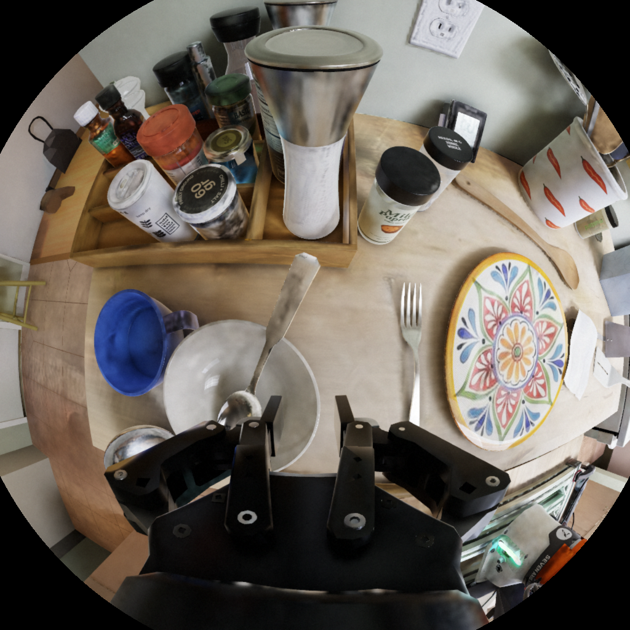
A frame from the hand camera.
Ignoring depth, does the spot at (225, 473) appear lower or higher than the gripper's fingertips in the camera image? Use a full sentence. In the camera image, the spot at (225, 473) appears lower than the gripper's fingertips.
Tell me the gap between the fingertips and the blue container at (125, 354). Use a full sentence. The straight-line distance between the gripper tips and the blue container at (125, 354) is 9.5 in.
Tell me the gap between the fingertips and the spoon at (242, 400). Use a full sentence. The straight-line distance between the gripper tips and the spoon at (242, 400) is 3.5 in.
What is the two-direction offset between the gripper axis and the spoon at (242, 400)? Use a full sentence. The alignment correction needed for the spoon at (242, 400) in the tool frame is 2.5 in to the left and 0.9 in down.
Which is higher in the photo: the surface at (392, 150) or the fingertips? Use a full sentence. The surface at (392, 150) is higher in the photo.
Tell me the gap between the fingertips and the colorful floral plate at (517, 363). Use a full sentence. The straight-line distance between the gripper tips and the colorful floral plate at (517, 363) is 11.5 in.
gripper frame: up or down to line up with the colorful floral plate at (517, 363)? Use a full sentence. In the gripper frame, pointing straight at the colorful floral plate at (517, 363) requires the gripper to move down.
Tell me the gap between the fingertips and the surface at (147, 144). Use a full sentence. The straight-line distance between the gripper tips and the surface at (147, 144) is 9.8 in.
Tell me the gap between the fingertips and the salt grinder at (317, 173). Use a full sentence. The straight-line distance between the gripper tips and the salt grinder at (317, 173) is 6.2 in.
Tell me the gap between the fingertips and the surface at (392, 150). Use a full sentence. The straight-line distance between the gripper tips and the surface at (392, 150) is 7.8 in.
